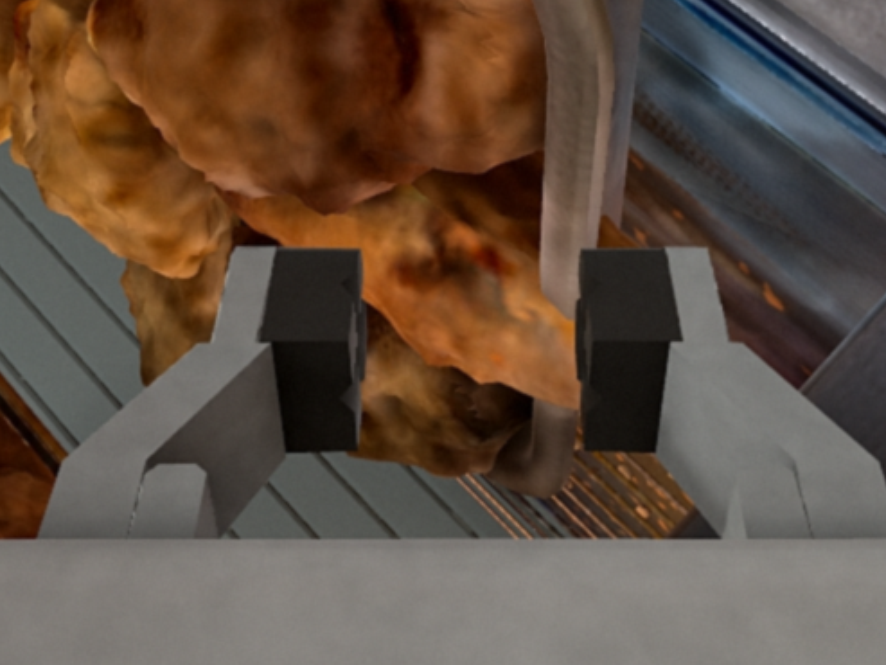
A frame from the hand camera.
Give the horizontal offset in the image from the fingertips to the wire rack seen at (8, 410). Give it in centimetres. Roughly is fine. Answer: 10 cm left
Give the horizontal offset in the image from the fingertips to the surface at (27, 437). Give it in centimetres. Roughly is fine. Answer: 10 cm left
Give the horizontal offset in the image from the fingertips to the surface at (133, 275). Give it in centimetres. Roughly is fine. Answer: 9 cm left
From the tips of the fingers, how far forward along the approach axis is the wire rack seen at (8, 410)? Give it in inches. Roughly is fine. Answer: approx. 3 in
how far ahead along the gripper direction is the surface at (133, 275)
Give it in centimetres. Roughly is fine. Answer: approx. 13 cm
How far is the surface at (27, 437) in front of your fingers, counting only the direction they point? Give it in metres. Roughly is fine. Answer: approx. 0.07 m
